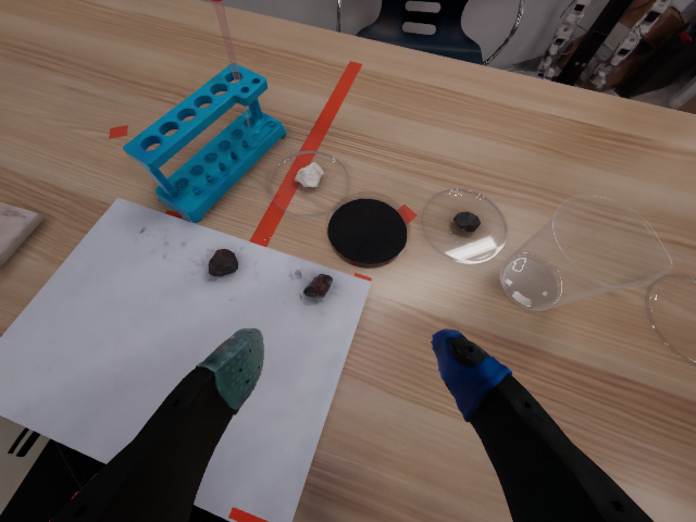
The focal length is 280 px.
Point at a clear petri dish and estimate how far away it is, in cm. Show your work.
Position in the image: (439, 218)
Edge pixels: (425, 206), (503, 245)
Size in the image = √((503 − 425)² + (245 − 206)²) = 87 px
True size ≈ 9.3 cm
Distance from the camera = focal length × true size ÷ size in the image = 280 × 9.3 ÷ 87 = 29.9 cm
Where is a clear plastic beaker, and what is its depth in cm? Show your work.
Position in the image: (620, 241)
Edge pixels: (569, 198), (592, 296)
Size in the image = √((592 − 569)² + (296 − 198)²) = 101 px
True size ≈ 7.7 cm
Distance from the camera = focal length × true size ÷ size in the image = 280 × 7.7 ÷ 101 = 21.3 cm
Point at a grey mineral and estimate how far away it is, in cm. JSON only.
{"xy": [467, 219], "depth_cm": 29.8}
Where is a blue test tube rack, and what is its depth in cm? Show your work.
Position in the image: (216, 168)
Edge pixels: (155, 188), (260, 107)
Size in the image = √((260 − 155)² + (188 − 107)²) = 133 px
True size ≈ 15.1 cm
Distance from the camera = focal length × true size ÷ size in the image = 280 × 15.1 ÷ 133 = 31.8 cm
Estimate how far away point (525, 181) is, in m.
0.34
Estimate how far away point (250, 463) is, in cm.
22.1
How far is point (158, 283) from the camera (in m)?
0.28
